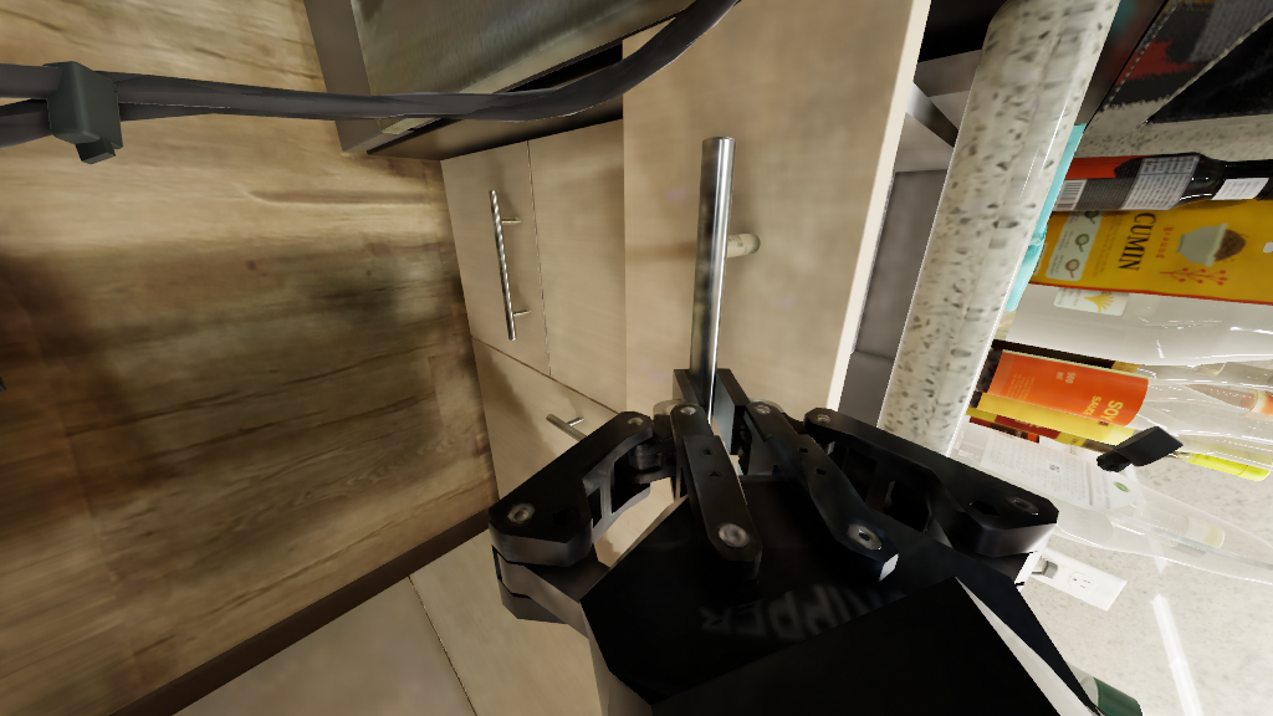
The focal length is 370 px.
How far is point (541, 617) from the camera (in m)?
0.086
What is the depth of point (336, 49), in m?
0.501
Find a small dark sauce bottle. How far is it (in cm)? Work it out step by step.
Position in the image: (1138, 182)
Edges: (1160, 154), (1163, 211)
Size in the image = √((1163 - 1160)² + (211 - 154)²) = 57 px
True size ≈ 5.2 cm
Distance = focal length · true size / size in the image = 370 · 5.2 / 57 = 33.8 cm
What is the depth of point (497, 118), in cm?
10.8
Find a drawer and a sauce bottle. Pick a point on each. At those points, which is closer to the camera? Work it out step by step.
Drawer: at (514, 290), depth ≈ 57.7 cm
Sauce bottle: at (1126, 409), depth ≈ 39.2 cm
Compare the depths: 39.2 < 57.7
Closer to the camera: sauce bottle
